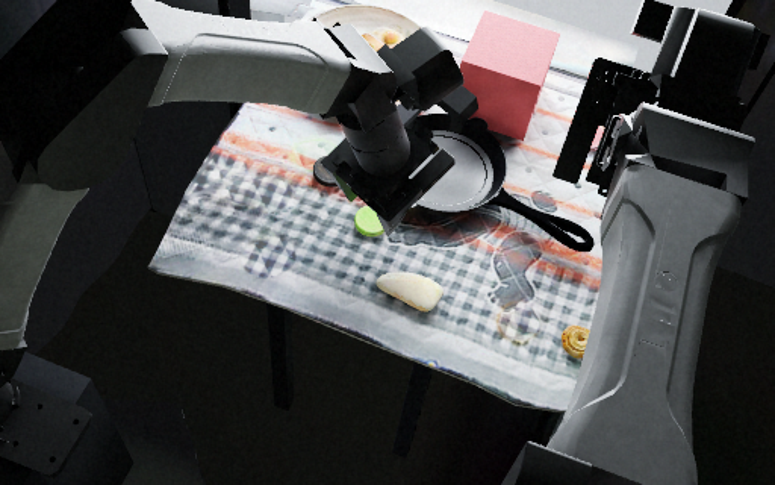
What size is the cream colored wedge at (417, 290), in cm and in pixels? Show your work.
Actual size ~ 6.7 cm
Edge pixels: (384, 274), (438, 301)
Size in pixels = sqrt((438 - 384)**2 + (301 - 274)**2) = 60 px
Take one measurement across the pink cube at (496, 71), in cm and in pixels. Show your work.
Actual size ~ 10.2 cm
Edge pixels: (461, 60), (543, 87)
Size in pixels = sqrt((543 - 461)**2 + (87 - 60)**2) = 86 px
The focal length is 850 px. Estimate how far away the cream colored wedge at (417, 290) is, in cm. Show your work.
Distance = focal length * actual size / size in pixels = 850 * 6.7 / 60 = 94.9 cm
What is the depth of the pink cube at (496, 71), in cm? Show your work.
Distance = focal length * actual size / size in pixels = 850 * 10.2 / 86 = 100.8 cm
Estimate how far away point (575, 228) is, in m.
0.96
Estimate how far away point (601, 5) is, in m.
1.19
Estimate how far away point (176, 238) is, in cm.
95.5
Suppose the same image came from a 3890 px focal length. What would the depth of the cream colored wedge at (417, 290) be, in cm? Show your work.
Distance = focal length * actual size / size in pixels = 3890 * 6.7 / 60 = 434.4 cm
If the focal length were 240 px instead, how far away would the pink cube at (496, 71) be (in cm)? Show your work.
Distance = focal length * actual size / size in pixels = 240 * 10.2 / 86 = 28.5 cm
